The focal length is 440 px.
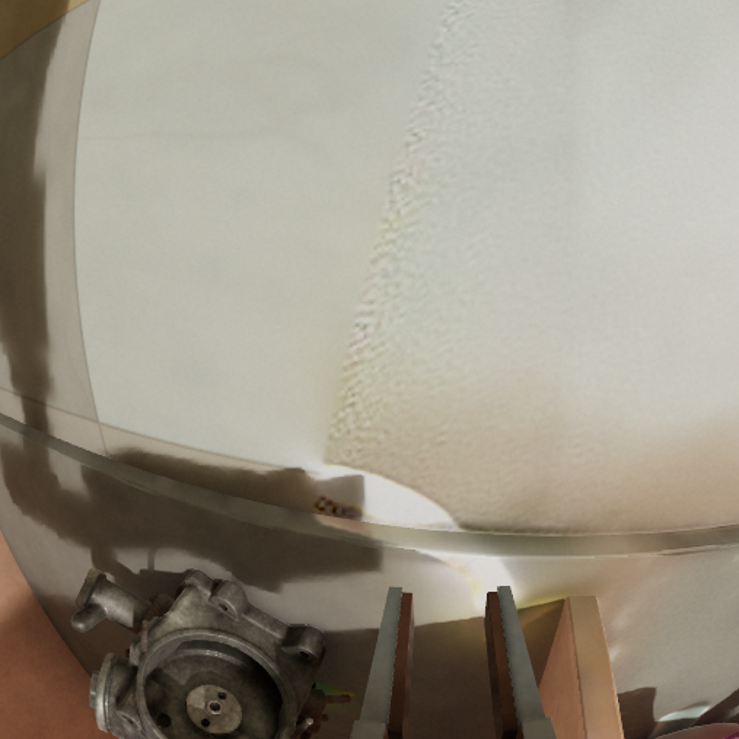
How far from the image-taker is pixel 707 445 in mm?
166

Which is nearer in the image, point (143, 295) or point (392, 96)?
point (392, 96)

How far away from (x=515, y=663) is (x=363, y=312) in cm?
15.0

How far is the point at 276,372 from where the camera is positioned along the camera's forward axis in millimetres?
217

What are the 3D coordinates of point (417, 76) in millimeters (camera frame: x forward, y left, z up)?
(155, -17, 124)

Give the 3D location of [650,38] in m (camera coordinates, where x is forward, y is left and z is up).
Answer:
(0.118, -0.116, 0.141)

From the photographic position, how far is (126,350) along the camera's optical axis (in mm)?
247

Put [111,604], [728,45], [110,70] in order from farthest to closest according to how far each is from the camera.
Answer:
1. [111,604]
2. [110,70]
3. [728,45]

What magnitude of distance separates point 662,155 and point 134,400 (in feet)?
1.044

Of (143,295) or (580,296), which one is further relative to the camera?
(143,295)

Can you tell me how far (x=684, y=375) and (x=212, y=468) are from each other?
26.0 centimetres

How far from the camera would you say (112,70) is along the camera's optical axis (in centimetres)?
19.6

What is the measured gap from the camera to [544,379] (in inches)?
7.08

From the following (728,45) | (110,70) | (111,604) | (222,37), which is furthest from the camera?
(111,604)

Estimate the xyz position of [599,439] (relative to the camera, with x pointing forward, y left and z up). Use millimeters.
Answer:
(181, -105, -35)

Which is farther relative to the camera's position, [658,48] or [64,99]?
[64,99]

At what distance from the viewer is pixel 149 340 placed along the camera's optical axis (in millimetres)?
238

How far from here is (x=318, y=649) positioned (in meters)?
0.236

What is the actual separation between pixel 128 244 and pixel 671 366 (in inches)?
11.51

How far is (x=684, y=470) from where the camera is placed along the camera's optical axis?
0.173 metres

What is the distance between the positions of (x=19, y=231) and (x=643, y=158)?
0.413m

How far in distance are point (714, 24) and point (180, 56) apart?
276 millimetres

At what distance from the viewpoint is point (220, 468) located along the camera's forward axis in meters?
0.249
